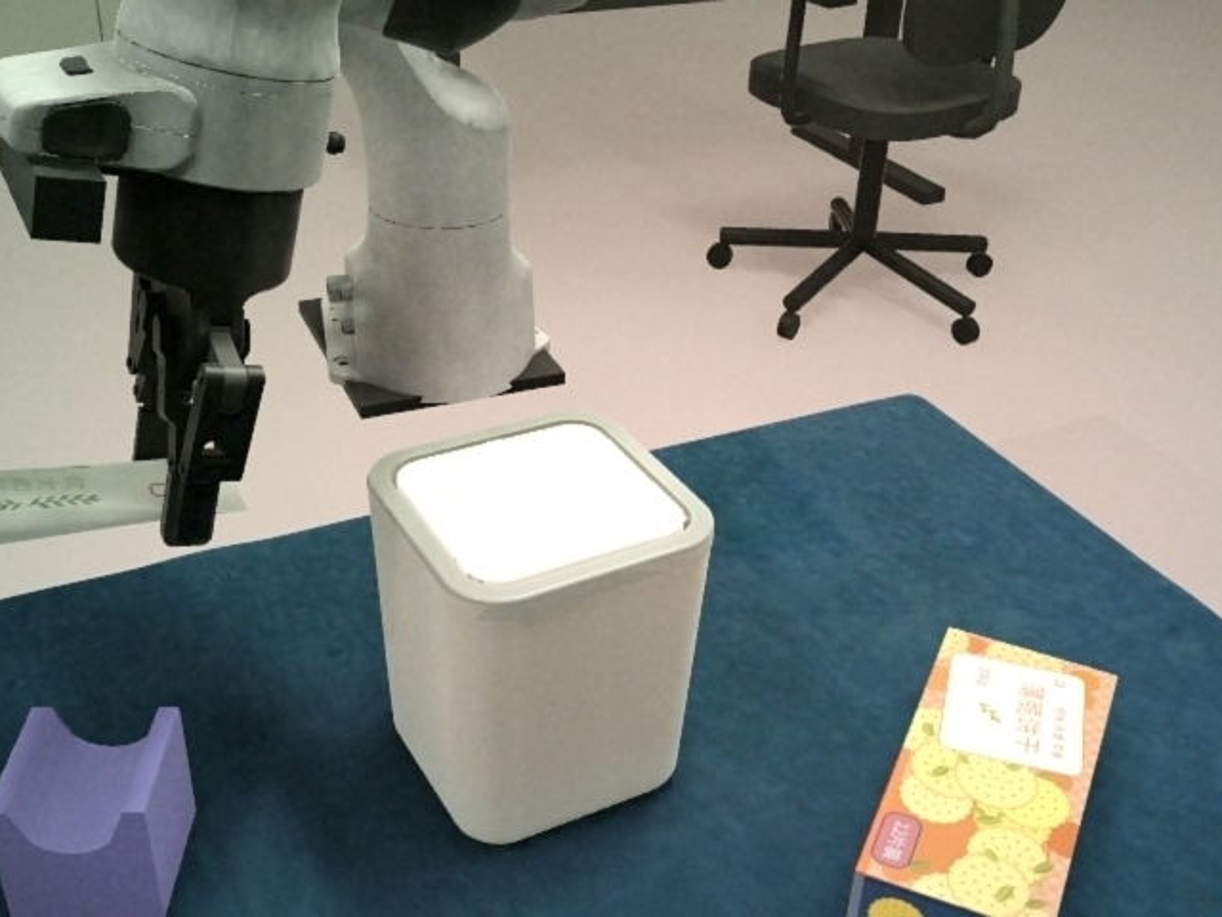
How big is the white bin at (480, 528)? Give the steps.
Physical size: about 21.2 cm
Edge pixels: (530, 418), (575, 819)
Size in pixels = sqrt((575 - 530)^2 + (819 - 418)^2) = 404 px
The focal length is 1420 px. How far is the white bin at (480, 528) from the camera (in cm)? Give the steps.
Depth = focal length * physical size / size in pixels = 1420 * 21.2 / 404 = 74.5 cm
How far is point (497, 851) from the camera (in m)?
0.729
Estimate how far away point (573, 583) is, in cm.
64.9
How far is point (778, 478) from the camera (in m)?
1.054
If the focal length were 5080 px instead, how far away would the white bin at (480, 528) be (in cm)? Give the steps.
Depth = focal length * physical size / size in pixels = 5080 * 21.2 / 404 = 266.6 cm
